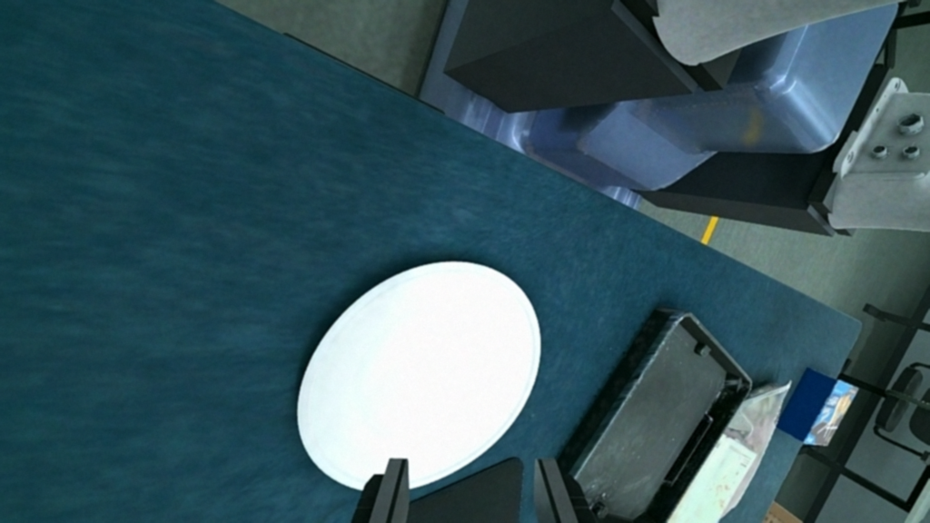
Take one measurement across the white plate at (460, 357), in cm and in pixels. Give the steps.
Real size ~ 20.6 cm
Opposite edges: (324, 472), (513, 283)
Size in the image = sqrt((513 - 324)**2 + (472 - 283)**2) = 267 px
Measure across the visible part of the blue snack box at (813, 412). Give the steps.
Real size ~ 14.0 cm
Opposite edges: (799, 440), (832, 377)
Size in the image = sqrt((832 - 799)**2 + (440 - 377)**2) = 71 px
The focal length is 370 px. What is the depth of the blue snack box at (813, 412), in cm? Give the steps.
Depth = focal length * real size / size in the image = 370 * 14.0 / 71 = 73.0 cm
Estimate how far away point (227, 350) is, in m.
0.238
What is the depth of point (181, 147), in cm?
19.8
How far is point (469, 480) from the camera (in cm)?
37.5
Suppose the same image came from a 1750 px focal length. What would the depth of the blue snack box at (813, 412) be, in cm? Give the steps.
Depth = focal length * real size / size in the image = 1750 * 14.0 / 71 = 345.1 cm
